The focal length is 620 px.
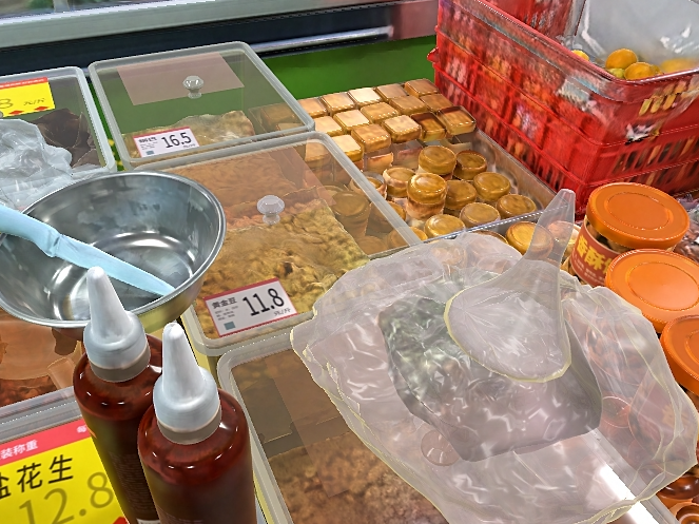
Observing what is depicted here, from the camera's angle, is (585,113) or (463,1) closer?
(585,113)

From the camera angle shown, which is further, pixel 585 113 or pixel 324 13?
pixel 324 13

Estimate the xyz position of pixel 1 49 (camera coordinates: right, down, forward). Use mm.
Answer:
(-851, -520, 1491)

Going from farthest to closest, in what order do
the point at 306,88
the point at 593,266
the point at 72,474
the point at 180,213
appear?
the point at 306,88 → the point at 593,266 → the point at 180,213 → the point at 72,474

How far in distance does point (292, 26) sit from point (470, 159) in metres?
0.980

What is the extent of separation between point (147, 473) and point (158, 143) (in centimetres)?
54.5

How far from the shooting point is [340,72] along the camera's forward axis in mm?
1922

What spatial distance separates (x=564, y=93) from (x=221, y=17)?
1.139 m

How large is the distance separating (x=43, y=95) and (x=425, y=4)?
1355mm

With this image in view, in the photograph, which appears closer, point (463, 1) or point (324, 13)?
point (463, 1)

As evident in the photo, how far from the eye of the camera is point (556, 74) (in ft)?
2.712

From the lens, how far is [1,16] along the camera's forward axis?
1605 mm

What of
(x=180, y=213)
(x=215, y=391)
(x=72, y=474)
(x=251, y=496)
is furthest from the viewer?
(x=180, y=213)

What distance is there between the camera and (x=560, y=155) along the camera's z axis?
0.867 m

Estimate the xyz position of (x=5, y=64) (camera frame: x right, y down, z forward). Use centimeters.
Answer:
(-84.7, -48.5, 150.2)

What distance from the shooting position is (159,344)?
308mm

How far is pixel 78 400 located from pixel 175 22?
5.066ft

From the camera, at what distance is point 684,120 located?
0.831 metres

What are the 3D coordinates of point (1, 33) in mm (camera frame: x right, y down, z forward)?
(-839, -551, 1471)

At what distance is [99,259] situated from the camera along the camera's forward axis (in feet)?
1.686

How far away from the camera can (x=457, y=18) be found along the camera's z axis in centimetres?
99.9

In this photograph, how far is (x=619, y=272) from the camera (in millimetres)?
597

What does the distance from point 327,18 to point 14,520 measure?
5.394ft
